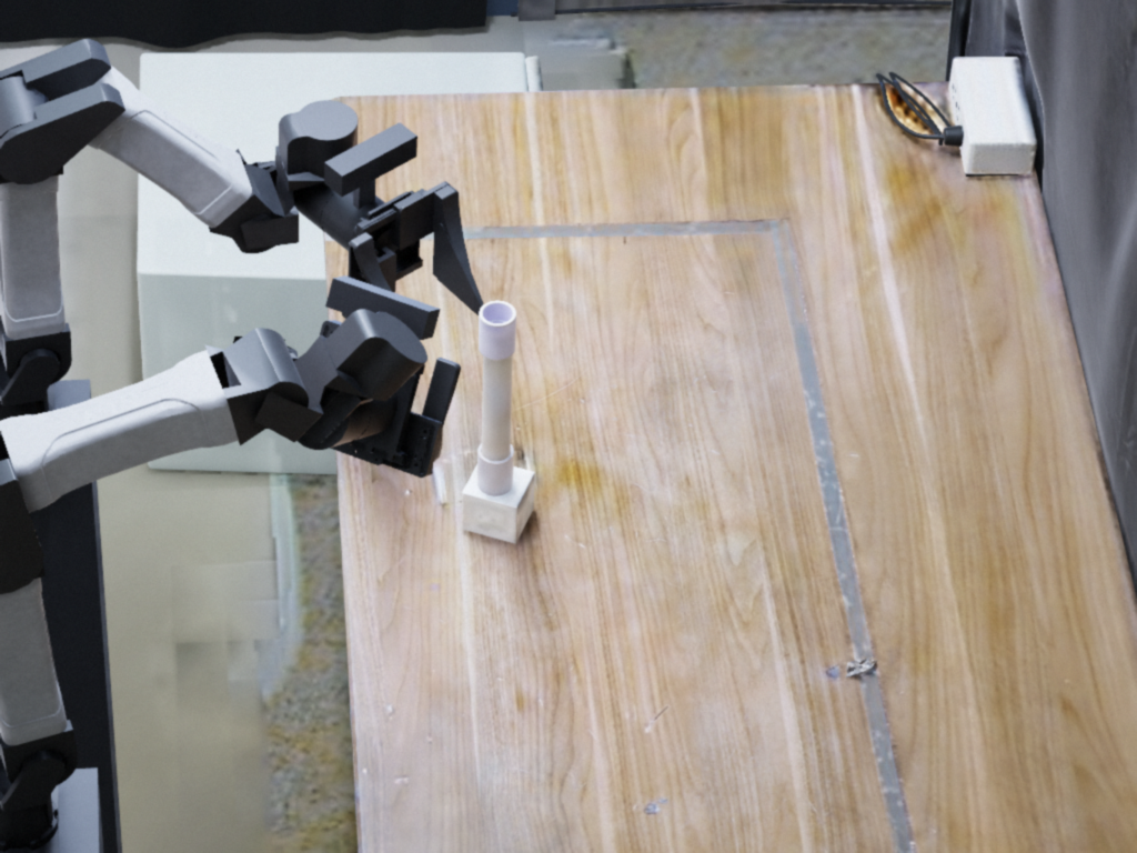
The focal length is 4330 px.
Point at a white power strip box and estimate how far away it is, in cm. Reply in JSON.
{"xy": [1008, 127], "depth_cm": 444.0}
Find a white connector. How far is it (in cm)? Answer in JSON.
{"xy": [493, 313], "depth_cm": 391.2}
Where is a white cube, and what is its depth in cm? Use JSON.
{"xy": [490, 512], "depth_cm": 404.2}
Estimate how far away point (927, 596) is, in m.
4.027
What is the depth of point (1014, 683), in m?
3.952
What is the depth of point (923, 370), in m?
4.245
